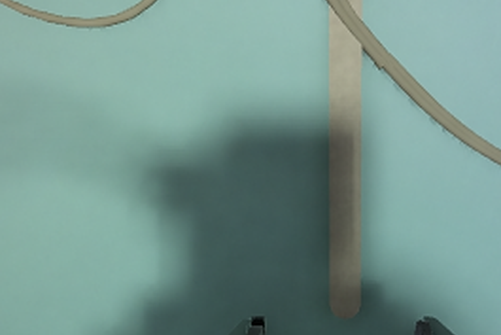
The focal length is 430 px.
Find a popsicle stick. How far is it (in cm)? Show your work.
Pixel: (341, 262)
Opposite edges: (345, 25), (345, 319)
Size in pixels = 319 - 25 = 294 px
True size: about 9.0 cm
Depth = focal length * true size / size in pixels = 430 * 9.0 / 294 = 13.2 cm
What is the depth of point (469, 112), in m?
0.131
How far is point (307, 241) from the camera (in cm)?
13.8
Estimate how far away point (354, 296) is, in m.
0.136
